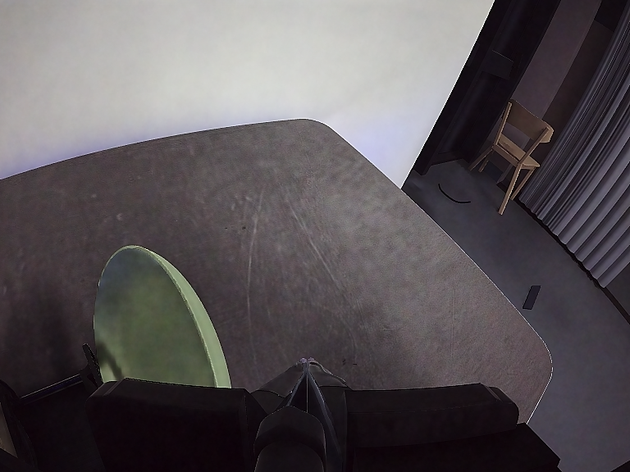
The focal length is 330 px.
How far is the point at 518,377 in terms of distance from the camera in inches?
15.99

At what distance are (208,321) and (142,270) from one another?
101mm

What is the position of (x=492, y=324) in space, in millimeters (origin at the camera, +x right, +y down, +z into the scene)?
(290, 144, 470)

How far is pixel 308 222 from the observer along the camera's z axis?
0.52m

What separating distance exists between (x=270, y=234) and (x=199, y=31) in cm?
37.6

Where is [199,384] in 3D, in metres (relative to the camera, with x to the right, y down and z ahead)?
(-0.081, 0.105, 0.204)

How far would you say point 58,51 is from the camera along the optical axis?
334mm

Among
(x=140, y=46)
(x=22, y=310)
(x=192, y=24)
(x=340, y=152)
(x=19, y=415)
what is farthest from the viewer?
(x=340, y=152)

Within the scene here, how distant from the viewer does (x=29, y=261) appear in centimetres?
32.0

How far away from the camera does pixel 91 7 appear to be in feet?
1.05

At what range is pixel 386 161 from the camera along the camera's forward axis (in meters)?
1.17

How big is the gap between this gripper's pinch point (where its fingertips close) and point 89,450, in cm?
27.4

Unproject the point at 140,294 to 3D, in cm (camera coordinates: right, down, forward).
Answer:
(-14.8, 5.0, 24.8)

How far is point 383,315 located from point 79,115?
23.05 inches

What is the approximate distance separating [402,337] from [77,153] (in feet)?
2.04

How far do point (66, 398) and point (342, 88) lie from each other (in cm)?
82.4

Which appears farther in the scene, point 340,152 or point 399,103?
point 399,103

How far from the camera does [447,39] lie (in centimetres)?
84.0

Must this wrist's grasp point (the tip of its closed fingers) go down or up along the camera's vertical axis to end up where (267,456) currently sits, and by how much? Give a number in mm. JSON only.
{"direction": "up", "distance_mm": 27}

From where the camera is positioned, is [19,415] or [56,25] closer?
[19,415]

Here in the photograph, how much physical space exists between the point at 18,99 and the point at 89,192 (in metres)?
0.21

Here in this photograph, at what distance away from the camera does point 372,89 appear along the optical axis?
836 millimetres

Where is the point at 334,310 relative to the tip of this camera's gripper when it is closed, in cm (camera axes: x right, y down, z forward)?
(2.8, 4.4, 29.9)

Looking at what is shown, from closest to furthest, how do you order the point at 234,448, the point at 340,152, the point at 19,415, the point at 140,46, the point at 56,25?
the point at 234,448 → the point at 19,415 → the point at 56,25 → the point at 140,46 → the point at 340,152

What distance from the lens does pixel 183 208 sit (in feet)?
1.52

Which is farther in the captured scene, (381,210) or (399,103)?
(399,103)

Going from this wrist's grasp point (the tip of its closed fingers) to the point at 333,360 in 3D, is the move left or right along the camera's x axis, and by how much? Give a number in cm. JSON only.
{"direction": "right", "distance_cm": 2.4}
